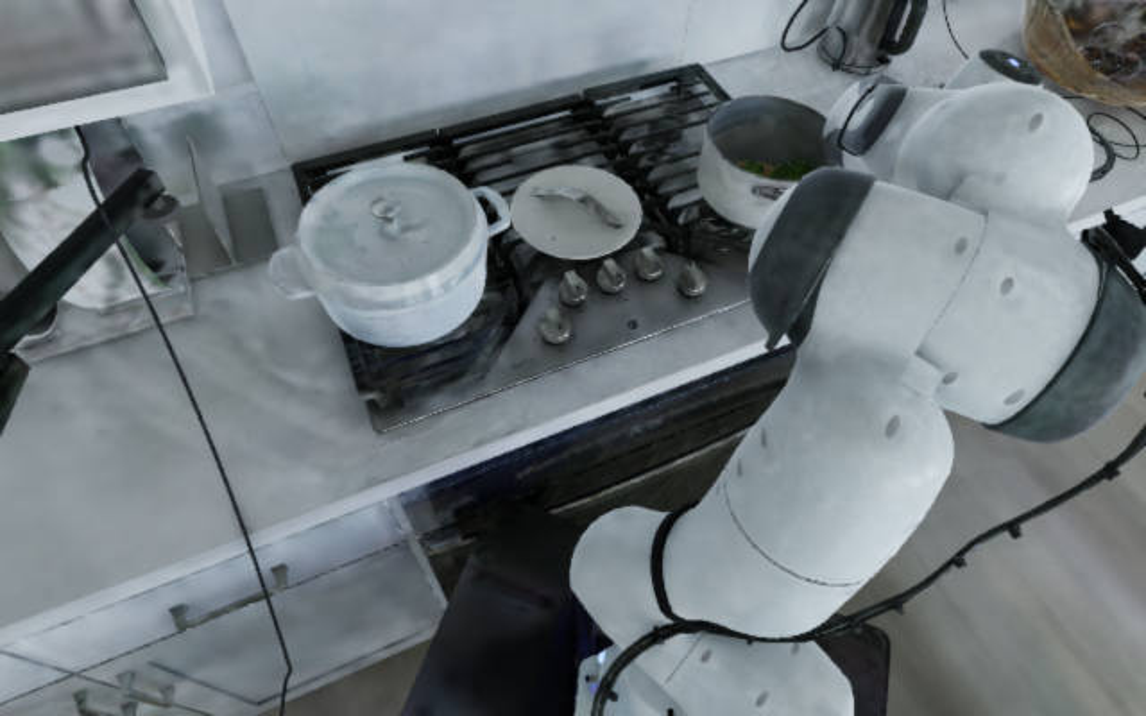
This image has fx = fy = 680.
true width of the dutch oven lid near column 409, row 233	23 centimetres
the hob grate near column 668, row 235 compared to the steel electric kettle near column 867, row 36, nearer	the hob grate
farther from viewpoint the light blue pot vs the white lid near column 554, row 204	the white lid
